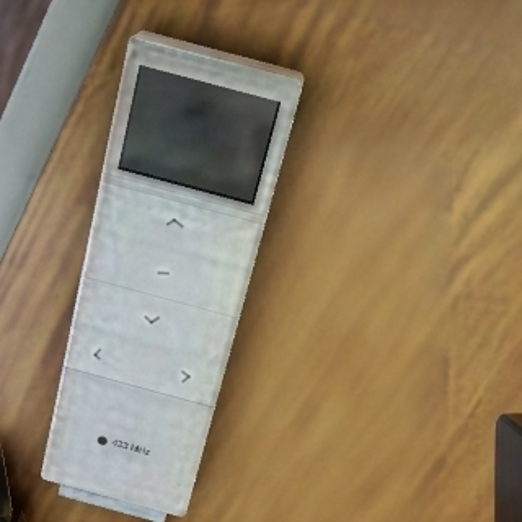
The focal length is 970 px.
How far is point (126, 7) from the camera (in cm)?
24.2
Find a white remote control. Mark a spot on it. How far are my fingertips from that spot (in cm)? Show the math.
Where the fingertips would meet: at (211, 470), depth ≈ 13.0 cm
White remote control: at (137, 289), depth ≈ 25.1 cm
Forward = object depth - fingertip depth = 25.1 - 13.0 = 12.1 cm
Right of the fingertips ≈ -2.1 cm
Down from the fingertips ≈ -2.1 cm
Distance = √(forward² + right² + down²) = √(12.1² + (-2.1)² + (-2.1)²) = 12.5 cm
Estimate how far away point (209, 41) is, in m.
0.24
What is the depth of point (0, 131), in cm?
26.1
